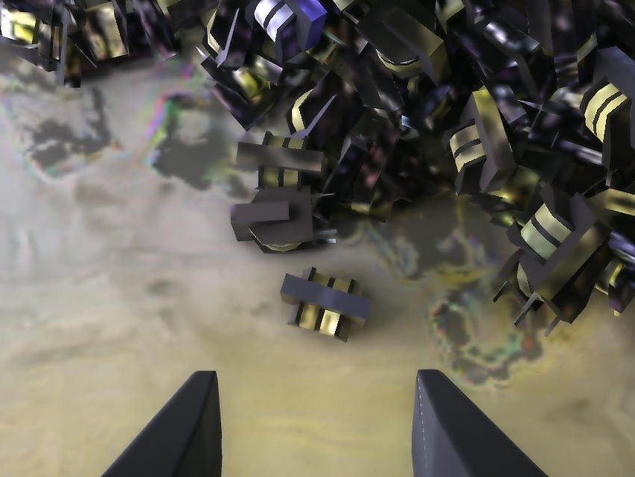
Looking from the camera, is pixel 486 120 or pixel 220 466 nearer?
pixel 220 466

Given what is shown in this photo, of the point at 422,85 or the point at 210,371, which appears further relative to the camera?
the point at 422,85

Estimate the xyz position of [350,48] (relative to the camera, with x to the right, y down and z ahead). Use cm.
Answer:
(0.6, -3.4, 15.5)

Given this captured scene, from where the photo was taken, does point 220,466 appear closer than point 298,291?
Yes

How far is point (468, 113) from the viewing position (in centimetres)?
15.7

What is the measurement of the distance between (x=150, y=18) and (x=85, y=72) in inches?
0.69

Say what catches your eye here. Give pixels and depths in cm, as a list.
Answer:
- coil [310, 297]: 14.7 cm

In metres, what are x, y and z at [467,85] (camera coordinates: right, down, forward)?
(0.027, -0.028, 0.159)

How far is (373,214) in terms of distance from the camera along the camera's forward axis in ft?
0.548

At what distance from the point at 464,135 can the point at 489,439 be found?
0.077 metres

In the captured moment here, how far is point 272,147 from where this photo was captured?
15.3cm

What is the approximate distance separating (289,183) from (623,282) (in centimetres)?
6.0

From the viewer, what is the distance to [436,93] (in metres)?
0.154

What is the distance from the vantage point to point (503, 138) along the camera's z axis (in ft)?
0.492

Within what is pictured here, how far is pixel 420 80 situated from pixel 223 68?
0.127 feet

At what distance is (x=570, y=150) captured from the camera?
14.9 centimetres

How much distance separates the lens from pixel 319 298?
0.147 metres

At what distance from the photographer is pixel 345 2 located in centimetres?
14.4
